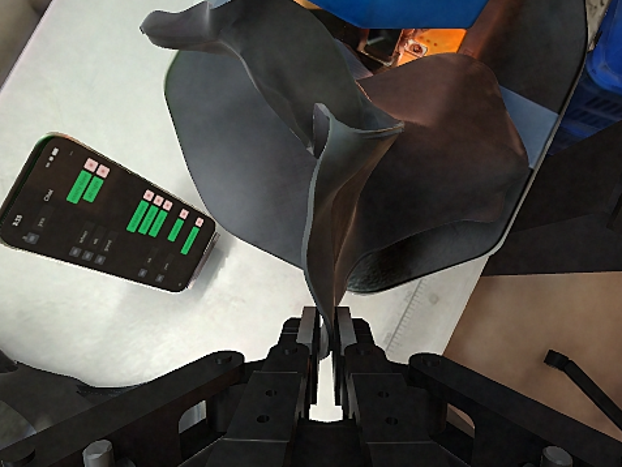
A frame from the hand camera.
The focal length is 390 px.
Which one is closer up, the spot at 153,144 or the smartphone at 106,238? The smartphone at 106,238.
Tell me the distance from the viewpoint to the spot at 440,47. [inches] It's roughly 10.0 in from the lens.
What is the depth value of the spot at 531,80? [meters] Roughly 0.254 m from the viewpoint.
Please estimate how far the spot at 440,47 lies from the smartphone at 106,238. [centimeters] ~26.9 cm
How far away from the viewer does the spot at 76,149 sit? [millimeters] About 266 mm.
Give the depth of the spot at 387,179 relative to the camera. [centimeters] Looks like 18.1 cm.
